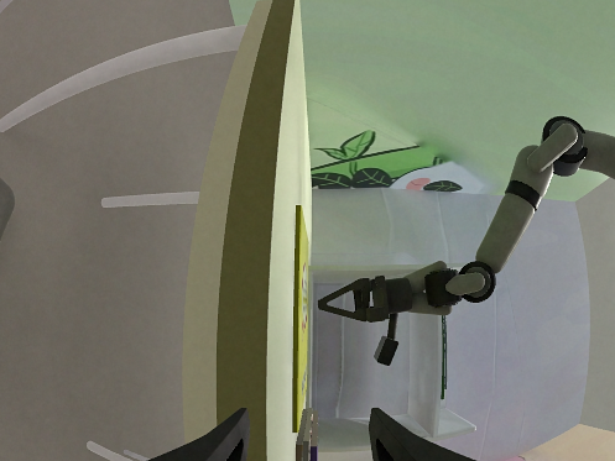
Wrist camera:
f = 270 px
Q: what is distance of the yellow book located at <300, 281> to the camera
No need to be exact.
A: approximately 25 cm
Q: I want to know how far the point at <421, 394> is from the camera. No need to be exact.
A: approximately 52 cm
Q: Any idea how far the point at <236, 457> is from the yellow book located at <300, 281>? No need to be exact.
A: approximately 18 cm
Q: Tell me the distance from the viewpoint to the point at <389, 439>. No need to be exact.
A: approximately 7 cm
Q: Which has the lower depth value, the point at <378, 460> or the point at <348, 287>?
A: the point at <378, 460>
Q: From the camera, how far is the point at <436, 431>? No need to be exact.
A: approximately 42 cm
